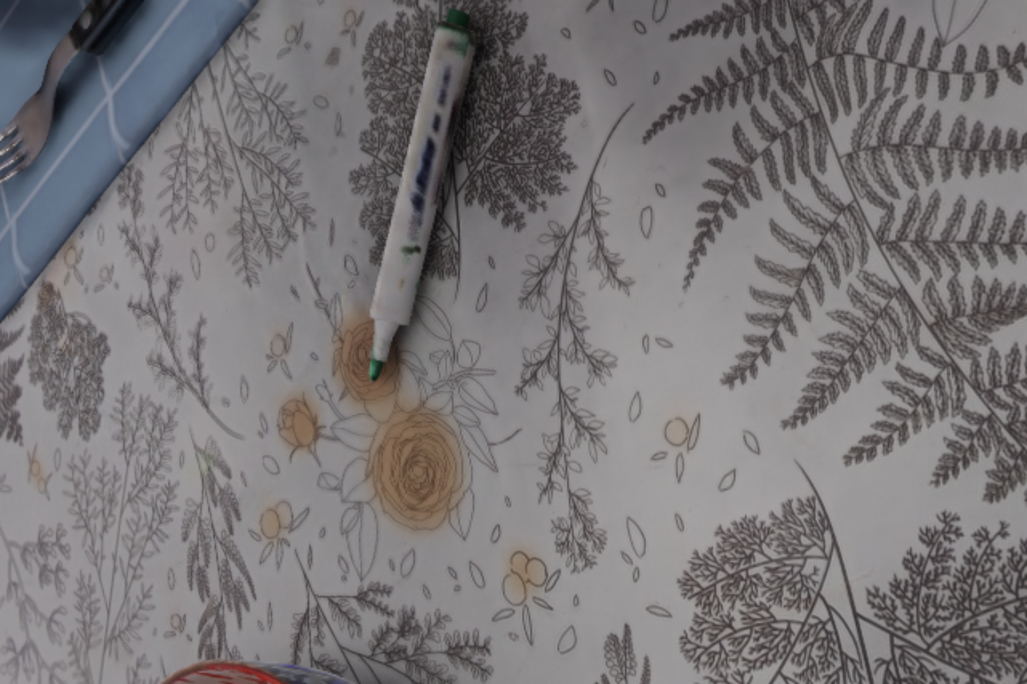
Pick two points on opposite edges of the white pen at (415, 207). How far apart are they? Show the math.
True size ≈ 11.7 cm
Edges: (374, 381), (462, 11)
Size in pixels = √((462 − 374)² + (381 − 11)²) = 380 px
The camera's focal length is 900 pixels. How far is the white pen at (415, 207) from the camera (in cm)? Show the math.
Distance = focal length × true size / size in pixels = 900 × 11.7 / 380 = 27.7 cm
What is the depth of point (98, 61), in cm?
37.2
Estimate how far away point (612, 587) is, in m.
0.25
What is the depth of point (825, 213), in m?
0.22
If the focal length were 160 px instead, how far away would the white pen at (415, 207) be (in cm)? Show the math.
Distance = focal length × true size / size in pixels = 160 × 11.7 / 380 = 4.9 cm
